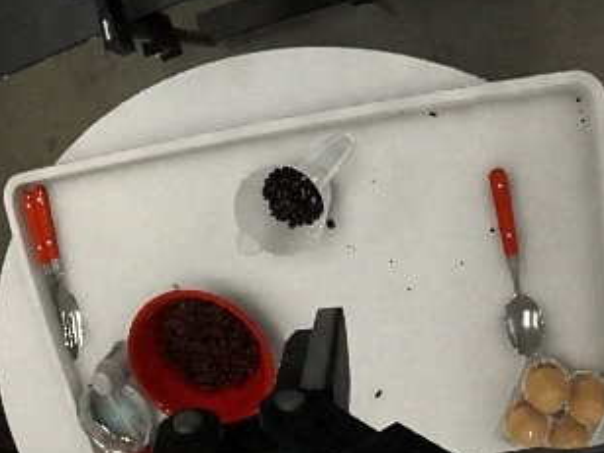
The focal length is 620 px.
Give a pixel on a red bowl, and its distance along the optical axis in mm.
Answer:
(151,373), 657 mm

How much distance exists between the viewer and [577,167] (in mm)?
550

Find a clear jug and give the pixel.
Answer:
(277, 240)

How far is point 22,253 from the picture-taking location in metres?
0.671

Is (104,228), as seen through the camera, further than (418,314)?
Yes

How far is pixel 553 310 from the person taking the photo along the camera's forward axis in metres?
0.589

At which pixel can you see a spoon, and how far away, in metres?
[528, 314], 0.592 metres

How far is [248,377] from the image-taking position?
66.5 centimetres

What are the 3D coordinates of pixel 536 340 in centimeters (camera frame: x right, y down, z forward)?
(23.4, 11.6, 58.2)

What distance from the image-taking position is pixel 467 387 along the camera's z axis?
62.8cm

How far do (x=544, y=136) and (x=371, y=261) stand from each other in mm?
211

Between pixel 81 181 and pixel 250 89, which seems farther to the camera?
pixel 81 181

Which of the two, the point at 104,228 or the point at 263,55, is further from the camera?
the point at 104,228

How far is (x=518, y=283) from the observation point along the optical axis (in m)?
0.586

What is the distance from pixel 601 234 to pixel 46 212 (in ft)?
1.954

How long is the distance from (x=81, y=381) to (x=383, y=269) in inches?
16.02

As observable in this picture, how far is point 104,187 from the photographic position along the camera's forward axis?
2.153 feet

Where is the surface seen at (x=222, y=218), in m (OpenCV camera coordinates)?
(-0.082, -0.008, 0.636)

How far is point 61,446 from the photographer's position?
0.775m

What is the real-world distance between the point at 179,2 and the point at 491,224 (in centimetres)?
35.8
